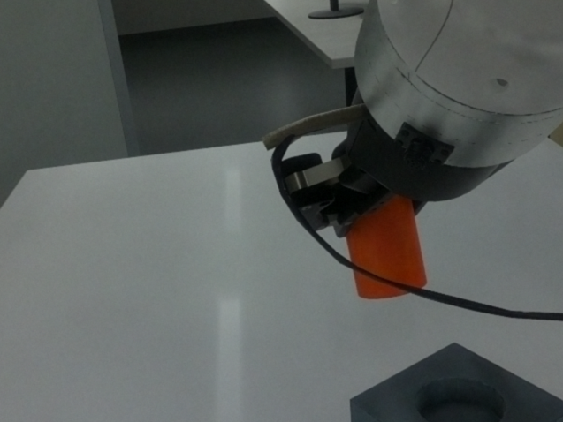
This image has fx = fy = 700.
What's the depth of the spot at x=429, y=202 in this frame? [millimetres] Leave out the unit.
867

Give me the depth of the spot at x=359, y=293. [millimetres] Leave out the unit.
453

Can you estimate how far the spot at x=19, y=48 is from the spot at x=359, y=293? [millimetres] Leave out the unit.
1290

What's the distance to the spot at x=430, y=128 from the camera position? [millimetres] Leave out the unit.
257

What's the distance from my viewpoint to the spot at x=19, y=48? [millimetres] Leave out the unit.
1514

